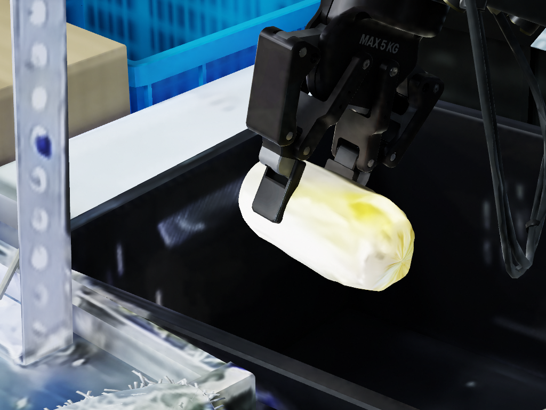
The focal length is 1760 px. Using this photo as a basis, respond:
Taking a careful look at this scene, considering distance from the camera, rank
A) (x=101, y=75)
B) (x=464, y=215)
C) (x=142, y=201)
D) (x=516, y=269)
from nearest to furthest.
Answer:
1. (x=516, y=269)
2. (x=142, y=201)
3. (x=464, y=215)
4. (x=101, y=75)

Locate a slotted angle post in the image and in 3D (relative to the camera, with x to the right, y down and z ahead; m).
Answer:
(41, 338), at (-0.136, 0.078, 1.033)

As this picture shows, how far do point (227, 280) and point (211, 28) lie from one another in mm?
1277

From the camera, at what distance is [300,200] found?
96.4 centimetres

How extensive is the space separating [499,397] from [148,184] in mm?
335

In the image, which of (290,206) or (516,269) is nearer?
(516,269)

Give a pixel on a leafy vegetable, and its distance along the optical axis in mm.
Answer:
(351, 246), 937 mm

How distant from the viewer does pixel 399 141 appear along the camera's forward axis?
1014 mm

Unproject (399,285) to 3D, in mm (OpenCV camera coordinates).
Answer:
(105, 67, 1457)

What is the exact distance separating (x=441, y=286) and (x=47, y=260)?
1.620 feet

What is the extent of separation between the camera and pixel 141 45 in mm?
2719

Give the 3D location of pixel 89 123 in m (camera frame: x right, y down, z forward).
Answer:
(-0.217, -0.097, 2.081)

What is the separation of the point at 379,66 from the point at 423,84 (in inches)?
1.62

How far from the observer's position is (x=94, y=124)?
6.848ft

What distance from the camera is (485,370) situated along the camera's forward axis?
140.7cm

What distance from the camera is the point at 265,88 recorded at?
36.98 inches

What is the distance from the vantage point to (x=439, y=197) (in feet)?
4.579

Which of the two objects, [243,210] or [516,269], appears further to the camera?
[243,210]

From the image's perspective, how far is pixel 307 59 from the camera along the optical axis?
0.930m
